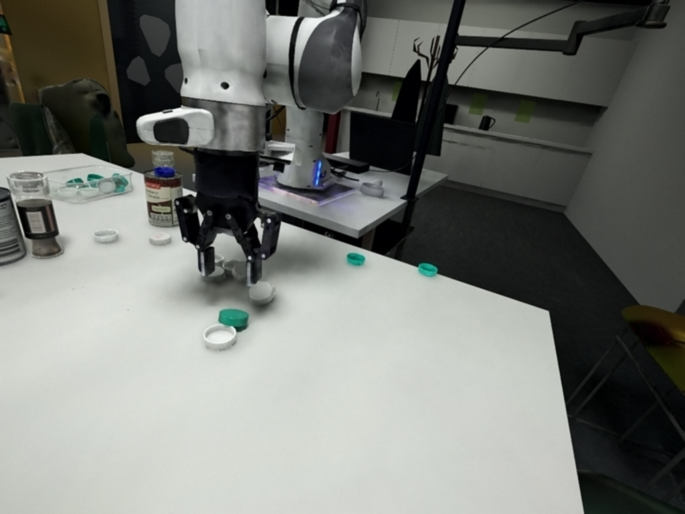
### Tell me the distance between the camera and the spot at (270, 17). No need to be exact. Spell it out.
Thirty-nine centimetres.

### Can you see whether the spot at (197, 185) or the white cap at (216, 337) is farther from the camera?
The white cap at (216, 337).

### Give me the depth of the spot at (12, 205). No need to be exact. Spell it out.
Fifty-one centimetres.

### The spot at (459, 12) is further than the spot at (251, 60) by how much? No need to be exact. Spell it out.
Sixty-three centimetres.

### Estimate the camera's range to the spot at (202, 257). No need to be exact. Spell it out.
Forty-four centimetres.

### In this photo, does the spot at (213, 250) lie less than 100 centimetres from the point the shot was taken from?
Yes.

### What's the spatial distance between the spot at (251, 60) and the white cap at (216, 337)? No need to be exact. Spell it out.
Thirty-three centimetres.

